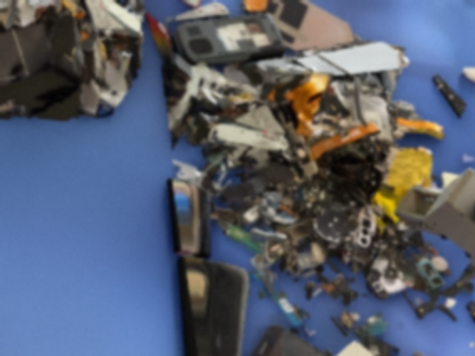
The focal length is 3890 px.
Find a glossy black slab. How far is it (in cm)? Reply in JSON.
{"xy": [180, 197], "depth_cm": 373.2}
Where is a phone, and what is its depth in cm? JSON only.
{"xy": [212, 348], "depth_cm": 364.1}
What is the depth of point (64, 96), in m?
3.726
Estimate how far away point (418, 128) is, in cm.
392.0
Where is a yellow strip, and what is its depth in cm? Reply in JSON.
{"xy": [398, 170], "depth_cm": 384.3}
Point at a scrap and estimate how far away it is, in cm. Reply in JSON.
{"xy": [346, 108], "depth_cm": 382.9}
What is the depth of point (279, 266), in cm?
375.2
